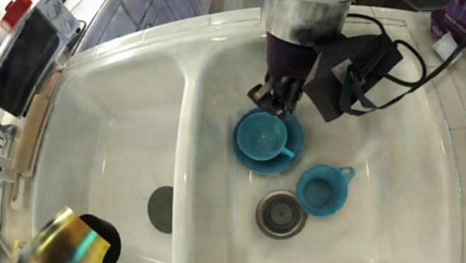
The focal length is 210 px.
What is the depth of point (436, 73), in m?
0.201
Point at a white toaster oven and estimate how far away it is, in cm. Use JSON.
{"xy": [30, 63], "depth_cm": 34.3}
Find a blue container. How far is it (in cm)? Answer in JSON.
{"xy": [262, 131], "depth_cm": 46.4}
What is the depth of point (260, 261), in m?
0.363
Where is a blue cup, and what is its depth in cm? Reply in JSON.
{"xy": [316, 195], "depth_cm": 40.1}
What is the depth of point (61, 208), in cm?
32.9
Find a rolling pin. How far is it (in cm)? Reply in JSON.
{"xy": [32, 126], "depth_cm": 28.8}
